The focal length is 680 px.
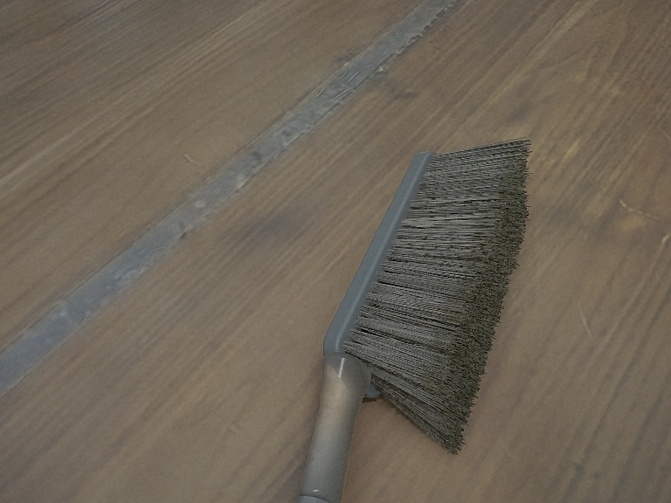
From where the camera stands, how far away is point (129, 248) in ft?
1.066

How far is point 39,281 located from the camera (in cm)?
31.5

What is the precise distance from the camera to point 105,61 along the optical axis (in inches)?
16.60

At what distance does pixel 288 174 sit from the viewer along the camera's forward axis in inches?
13.83

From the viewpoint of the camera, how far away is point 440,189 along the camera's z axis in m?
0.289

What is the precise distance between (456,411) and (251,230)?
13.4cm

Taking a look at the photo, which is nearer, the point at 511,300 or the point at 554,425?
the point at 554,425

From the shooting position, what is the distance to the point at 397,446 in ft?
0.842

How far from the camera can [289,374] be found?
27.8 centimetres

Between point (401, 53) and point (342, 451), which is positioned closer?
point (342, 451)

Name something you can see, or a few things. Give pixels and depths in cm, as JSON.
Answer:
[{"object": "grey brush", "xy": [446, 307], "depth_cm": 25.8}]

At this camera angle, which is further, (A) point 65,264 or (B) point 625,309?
(A) point 65,264

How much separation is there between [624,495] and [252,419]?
13.9cm

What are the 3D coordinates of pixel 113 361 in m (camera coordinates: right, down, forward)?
(-0.094, 0.047, 0.286)

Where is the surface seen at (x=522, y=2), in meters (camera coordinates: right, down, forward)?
(0.121, -0.161, 0.439)

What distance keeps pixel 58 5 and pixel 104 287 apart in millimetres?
255

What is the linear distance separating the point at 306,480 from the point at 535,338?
11.8cm

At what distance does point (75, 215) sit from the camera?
13.41 inches
